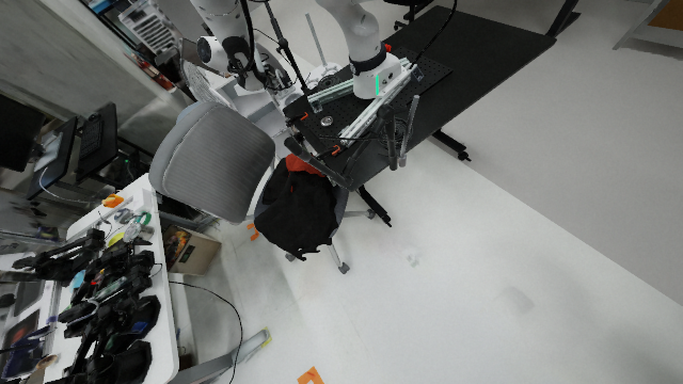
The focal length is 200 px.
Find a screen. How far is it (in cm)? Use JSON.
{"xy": [15, 130], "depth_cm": 138.7}
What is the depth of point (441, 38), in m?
0.928
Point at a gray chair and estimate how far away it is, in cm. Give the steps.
Position in the image: (188, 159)
Endpoints: (199, 209), (241, 114)
Apparent size = √((241 − 199)² + (209 − 114)²) = 104 px
True size ≈ 44.4 cm
Distance = focal length × true size / apparent size = 200 × 44.4 / 104 = 85.4 cm
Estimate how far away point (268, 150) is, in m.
1.051
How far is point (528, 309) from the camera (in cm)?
101.7
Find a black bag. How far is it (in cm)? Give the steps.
Position in the image: (290, 229)
Endpoints: (282, 249), (317, 173)
Apparent size = √((317 − 282)² + (249 − 173)²) = 84 px
True size ≈ 34.8 cm
Distance = focal length × true size / apparent size = 200 × 34.8 / 84 = 82.9 cm
